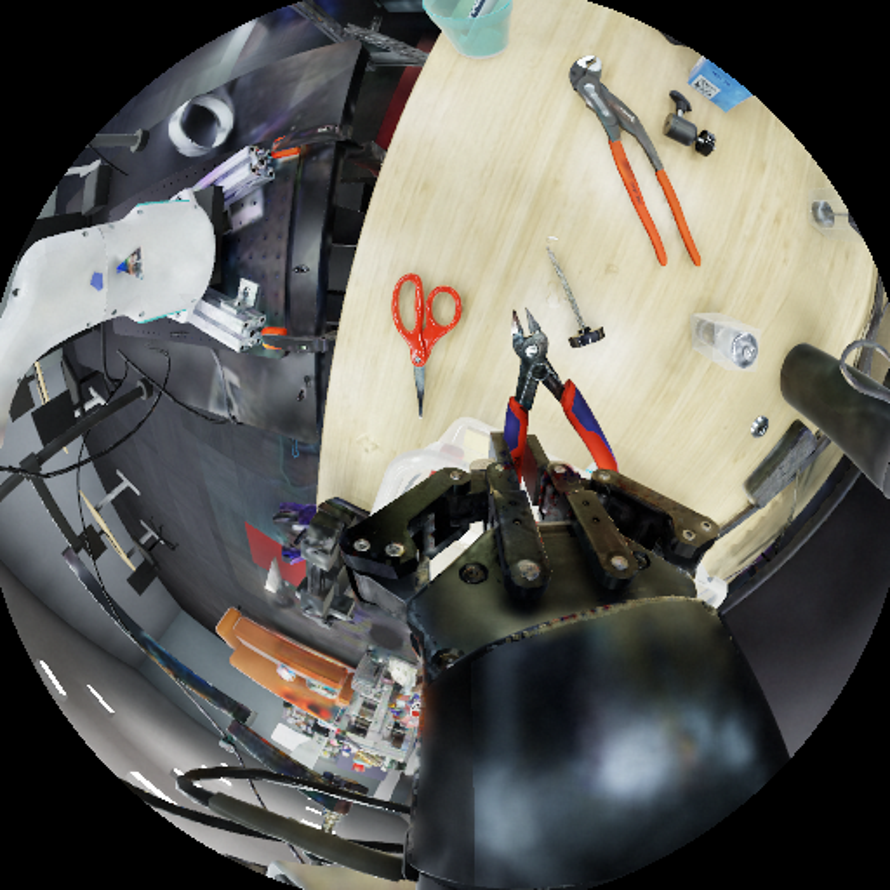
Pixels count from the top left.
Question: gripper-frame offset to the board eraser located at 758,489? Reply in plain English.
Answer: 36.5 centimeters right, 9.1 centimeters down and 7.2 centimeters forward in the hand's frame.

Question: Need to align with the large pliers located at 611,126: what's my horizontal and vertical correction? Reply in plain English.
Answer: Adjust 11.1 centimeters right and 26.7 centimeters up.

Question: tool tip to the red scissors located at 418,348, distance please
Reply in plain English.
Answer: 19.2 centimeters away.

